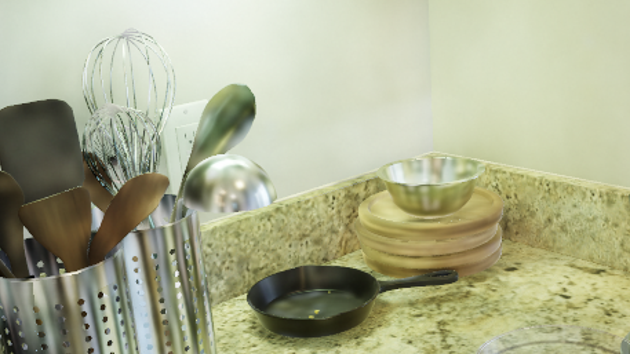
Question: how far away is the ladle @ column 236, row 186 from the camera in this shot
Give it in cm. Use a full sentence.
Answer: The ladle @ column 236, row 186 lies at roughly 77.8 centimeters from the camera.

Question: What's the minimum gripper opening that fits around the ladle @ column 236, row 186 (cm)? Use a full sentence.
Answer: The ladle @ column 236, row 186 measures 8.0 centimeters across.

